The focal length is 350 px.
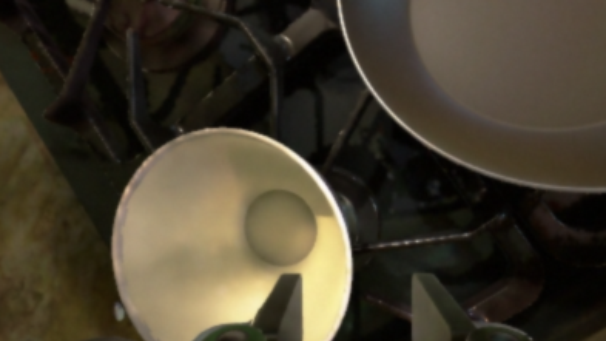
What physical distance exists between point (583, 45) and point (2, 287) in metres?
0.510

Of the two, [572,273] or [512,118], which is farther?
[572,273]

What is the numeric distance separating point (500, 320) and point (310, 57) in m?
0.221

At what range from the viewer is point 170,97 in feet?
1.003

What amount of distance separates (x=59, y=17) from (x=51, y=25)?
0.035ft

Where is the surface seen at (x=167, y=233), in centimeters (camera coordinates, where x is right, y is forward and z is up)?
(-6.9, 19.7, -3.3)

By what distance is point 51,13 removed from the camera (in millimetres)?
340

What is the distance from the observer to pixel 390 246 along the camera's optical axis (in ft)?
0.649

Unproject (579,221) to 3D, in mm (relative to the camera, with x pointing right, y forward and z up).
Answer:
(184, 209, -34)

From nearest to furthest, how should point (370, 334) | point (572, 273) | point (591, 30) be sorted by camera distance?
point (591, 30), point (572, 273), point (370, 334)

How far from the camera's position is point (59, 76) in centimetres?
30.4

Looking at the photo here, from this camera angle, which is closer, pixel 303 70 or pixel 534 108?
pixel 534 108

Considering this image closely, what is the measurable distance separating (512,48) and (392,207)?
13.1cm

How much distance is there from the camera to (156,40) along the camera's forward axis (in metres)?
0.282

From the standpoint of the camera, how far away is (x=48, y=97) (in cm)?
34.7

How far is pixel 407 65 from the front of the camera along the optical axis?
6.98 inches

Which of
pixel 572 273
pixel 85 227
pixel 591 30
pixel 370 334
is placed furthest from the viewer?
pixel 85 227

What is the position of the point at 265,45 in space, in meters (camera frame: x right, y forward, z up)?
(-0.021, 0.222, 0.079)

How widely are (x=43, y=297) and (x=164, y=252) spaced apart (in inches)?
9.87

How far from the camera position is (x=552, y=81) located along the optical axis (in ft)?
0.503

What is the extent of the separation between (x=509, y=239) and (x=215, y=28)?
0.259m

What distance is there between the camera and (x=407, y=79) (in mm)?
173

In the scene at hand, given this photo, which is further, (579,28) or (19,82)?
(19,82)
